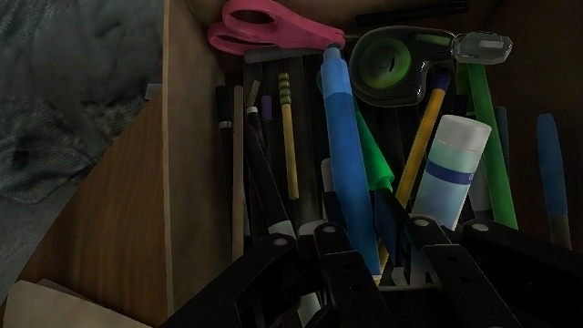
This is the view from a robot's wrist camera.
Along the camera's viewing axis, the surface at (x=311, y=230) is five inches out.
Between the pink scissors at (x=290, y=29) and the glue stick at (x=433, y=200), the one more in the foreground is the glue stick.
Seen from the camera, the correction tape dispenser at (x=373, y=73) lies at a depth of eight inches.
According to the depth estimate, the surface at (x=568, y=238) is six inches from the camera.
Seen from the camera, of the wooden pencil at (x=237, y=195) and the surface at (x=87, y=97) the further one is the surface at (x=87, y=97).
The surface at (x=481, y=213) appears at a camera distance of seven inches.
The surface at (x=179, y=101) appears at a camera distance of six inches.
